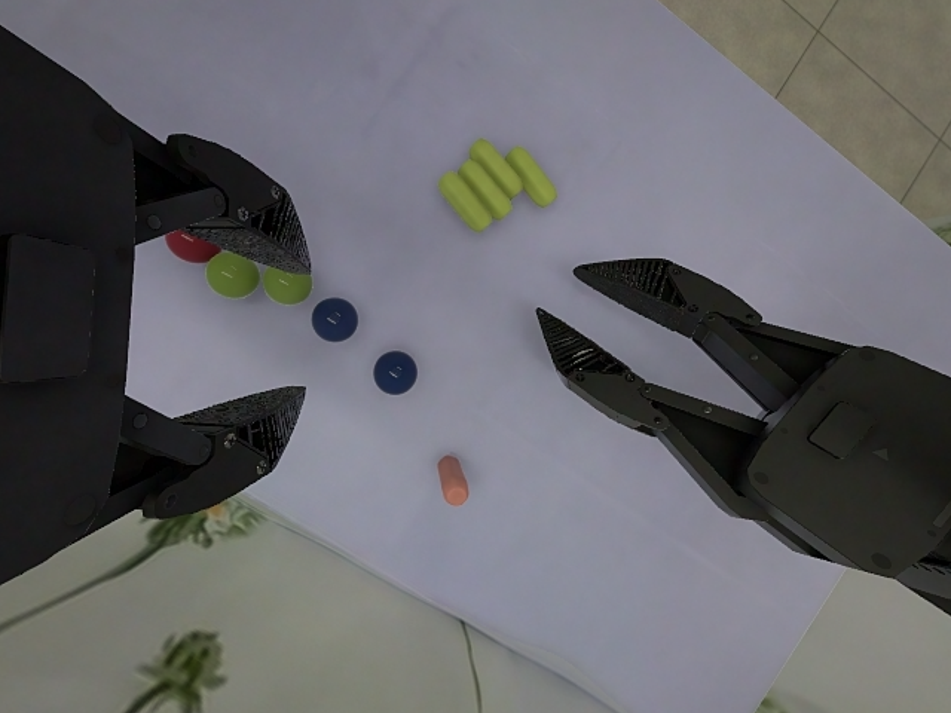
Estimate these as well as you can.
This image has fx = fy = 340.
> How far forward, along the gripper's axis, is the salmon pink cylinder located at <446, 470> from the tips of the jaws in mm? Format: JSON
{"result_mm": 75}
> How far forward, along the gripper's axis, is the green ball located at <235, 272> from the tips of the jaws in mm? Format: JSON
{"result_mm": 33}
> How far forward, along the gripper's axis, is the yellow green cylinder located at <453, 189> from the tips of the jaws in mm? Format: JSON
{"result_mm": 68}
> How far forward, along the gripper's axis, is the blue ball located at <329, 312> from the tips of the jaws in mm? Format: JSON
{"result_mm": 45}
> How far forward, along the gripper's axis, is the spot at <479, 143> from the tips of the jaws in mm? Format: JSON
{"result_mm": 70}
